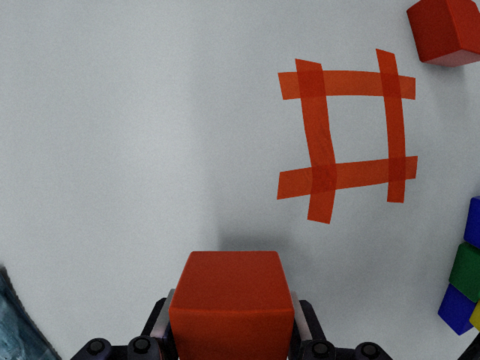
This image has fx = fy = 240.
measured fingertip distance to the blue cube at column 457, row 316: 26 centimeters.
